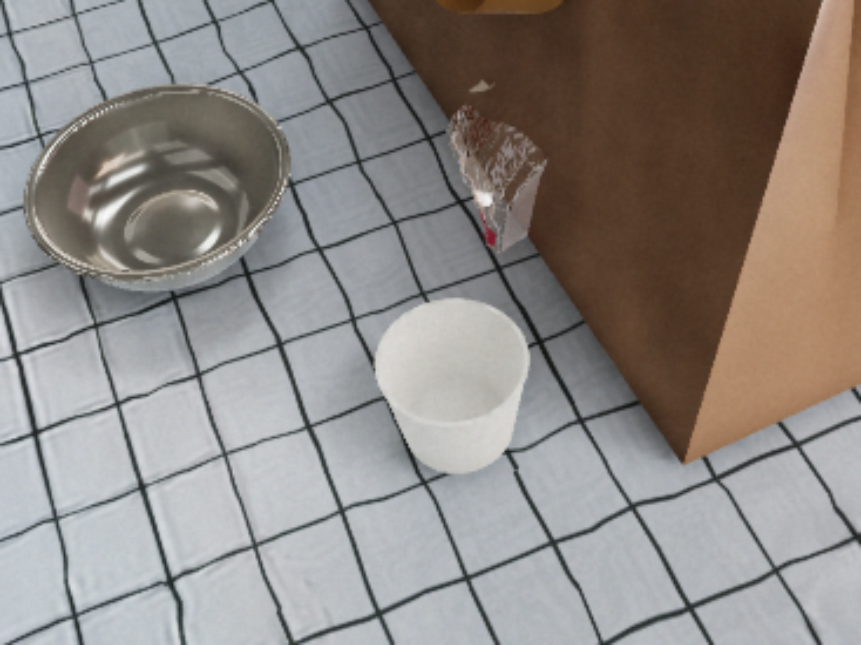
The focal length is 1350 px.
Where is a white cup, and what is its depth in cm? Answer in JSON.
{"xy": [465, 378], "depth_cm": 60.8}
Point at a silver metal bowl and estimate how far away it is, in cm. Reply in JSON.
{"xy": [113, 200], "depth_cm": 69.7}
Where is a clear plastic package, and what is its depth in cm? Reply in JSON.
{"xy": [503, 155], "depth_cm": 64.7}
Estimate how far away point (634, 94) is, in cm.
51.7
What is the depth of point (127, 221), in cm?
68.9
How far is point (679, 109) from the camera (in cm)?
49.0
